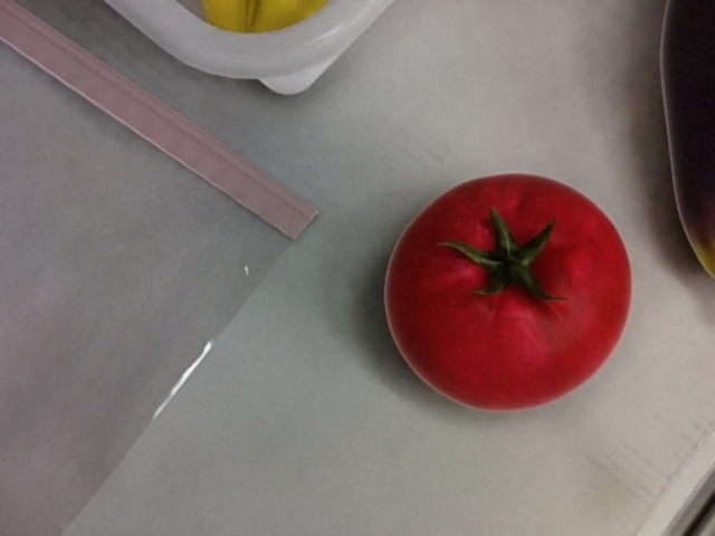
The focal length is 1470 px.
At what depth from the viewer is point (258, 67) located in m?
0.450

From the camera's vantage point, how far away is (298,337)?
529mm

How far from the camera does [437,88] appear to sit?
21.99 inches

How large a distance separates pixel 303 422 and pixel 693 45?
187 mm

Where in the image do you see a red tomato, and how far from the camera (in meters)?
(504, 322), 0.464 meters

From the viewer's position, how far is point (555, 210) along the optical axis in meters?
0.475

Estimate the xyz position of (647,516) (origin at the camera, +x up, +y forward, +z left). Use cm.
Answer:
(-8.5, 50.1, -9.9)

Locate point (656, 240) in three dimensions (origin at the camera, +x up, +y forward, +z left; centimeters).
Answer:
(1.0, 53.4, -10.8)

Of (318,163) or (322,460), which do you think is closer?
(322,460)

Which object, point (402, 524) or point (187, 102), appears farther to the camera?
point (187, 102)

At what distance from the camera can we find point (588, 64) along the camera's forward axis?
558 millimetres

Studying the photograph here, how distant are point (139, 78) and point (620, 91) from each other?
184mm

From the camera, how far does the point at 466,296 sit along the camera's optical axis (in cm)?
46.6

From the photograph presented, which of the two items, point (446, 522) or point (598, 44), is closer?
point (446, 522)

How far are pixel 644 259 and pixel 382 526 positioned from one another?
0.135 meters

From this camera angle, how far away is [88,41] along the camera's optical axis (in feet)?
1.882

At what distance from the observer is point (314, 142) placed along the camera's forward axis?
0.554 metres
